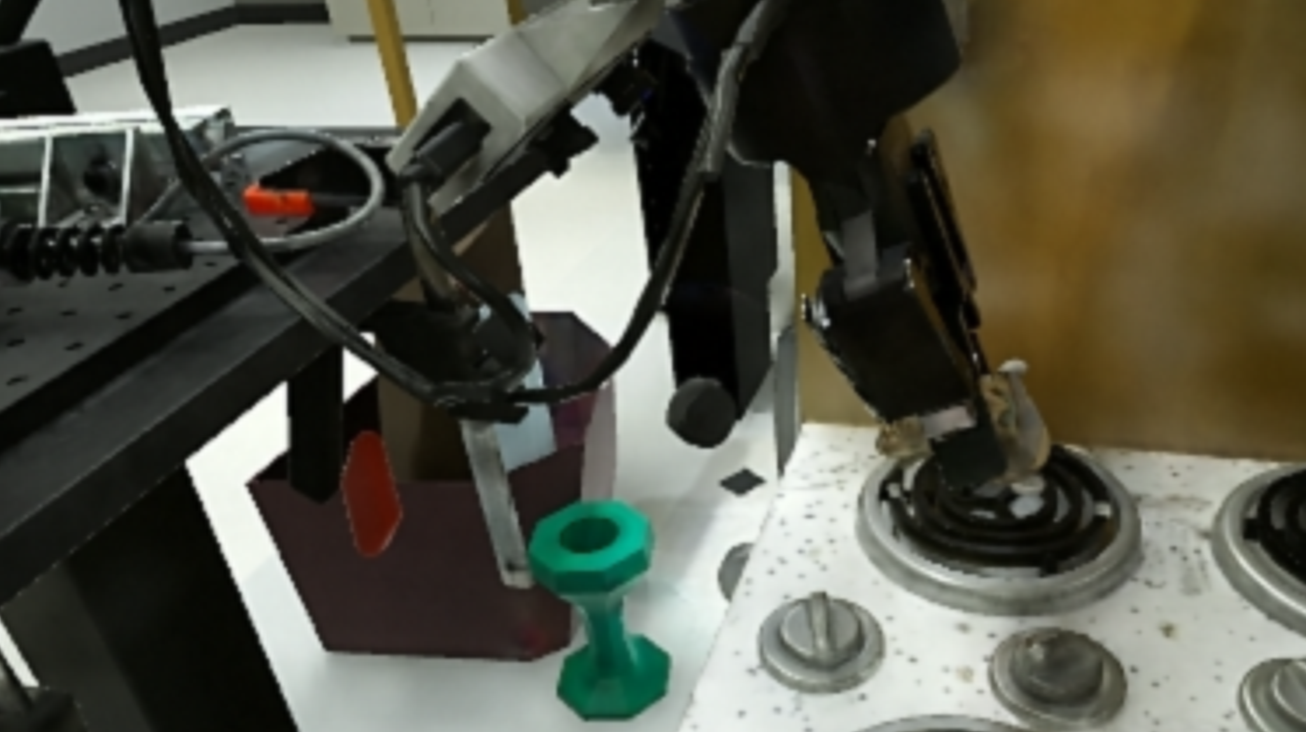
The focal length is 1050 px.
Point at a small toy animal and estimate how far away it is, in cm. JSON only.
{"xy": [1010, 422], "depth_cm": 35.4}
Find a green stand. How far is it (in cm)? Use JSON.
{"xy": [600, 681], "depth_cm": 118.9}
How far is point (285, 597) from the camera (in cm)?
139.2
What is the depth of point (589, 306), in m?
2.12
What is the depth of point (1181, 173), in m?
0.47
